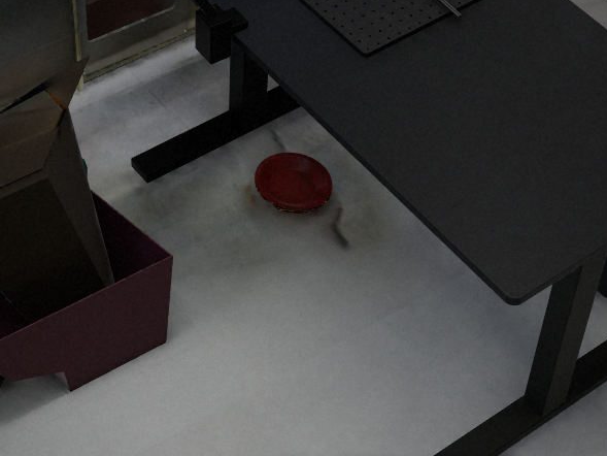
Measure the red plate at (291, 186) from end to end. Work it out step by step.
Real span ≈ 17.4 cm
Edge pixels: (255, 181), (331, 181)
Span in the image = 331 − 255 = 76 px
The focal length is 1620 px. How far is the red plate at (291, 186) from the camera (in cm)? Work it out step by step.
Distance from the camera = focal length × real span / span in the image = 1620 × 17.4 / 76 = 370.9 cm
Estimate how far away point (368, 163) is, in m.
2.795
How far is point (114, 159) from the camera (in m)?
3.705
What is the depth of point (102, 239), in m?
3.253
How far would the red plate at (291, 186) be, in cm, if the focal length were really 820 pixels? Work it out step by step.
Distance from the camera = focal length × real span / span in the image = 820 × 17.4 / 76 = 187.7 cm
